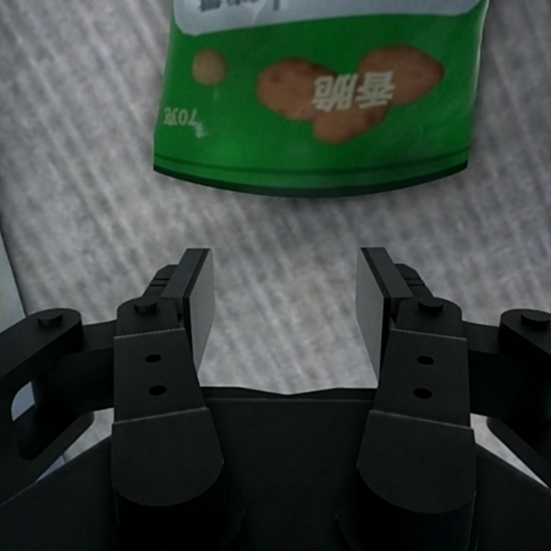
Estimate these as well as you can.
- Is the closest approach of the TCP's axis to the spot at pixel (52,42) within 2 inches?
[a] Yes
[b] No
- [b]
- State the lateral offset of the spot at pixel (30,201) with respect to the gripper tips.
[a] 3.7 inches to the left
[b] 3.7 inches to the right
- [a]
- What's the vertical misalignment between the gripper heading and the spot at pixel (30,201), seen in the wrist cam, in inches?
- 0.4 inches up
- Would moving the gripper 3.8 inches in its pointing direction leave it still before the spot at pixel (52,42)?
[a] Yes
[b] No
- [b]
- Would the hand remain short of the spot at pixel (30,201) following a 1 inch forward move along its axis?
[a] No
[b] Yes
- [b]
